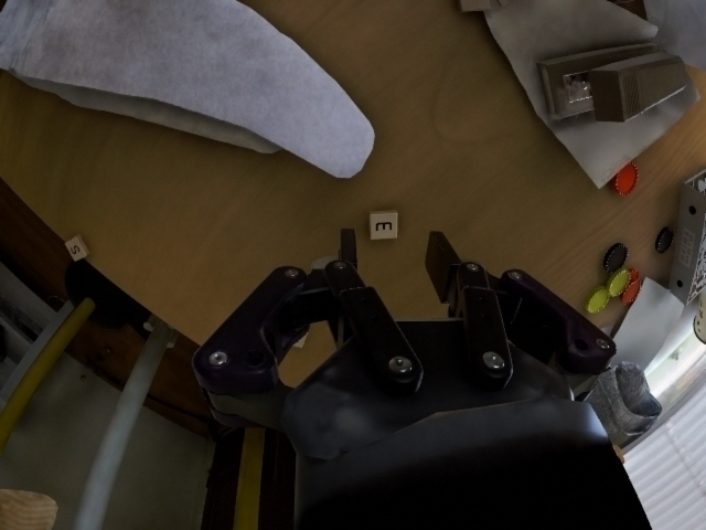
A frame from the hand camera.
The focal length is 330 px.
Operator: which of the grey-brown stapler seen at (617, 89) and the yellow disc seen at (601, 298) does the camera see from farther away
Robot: the yellow disc
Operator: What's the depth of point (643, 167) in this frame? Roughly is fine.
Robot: about 21 centimetres
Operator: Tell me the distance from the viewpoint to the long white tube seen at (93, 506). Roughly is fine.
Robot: about 23 centimetres
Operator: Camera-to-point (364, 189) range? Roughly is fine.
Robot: about 21 centimetres
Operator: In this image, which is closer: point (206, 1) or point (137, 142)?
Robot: point (206, 1)
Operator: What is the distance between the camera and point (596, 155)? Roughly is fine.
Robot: about 19 centimetres
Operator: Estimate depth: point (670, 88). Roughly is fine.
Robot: about 13 centimetres
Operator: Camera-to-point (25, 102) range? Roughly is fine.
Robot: about 15 centimetres
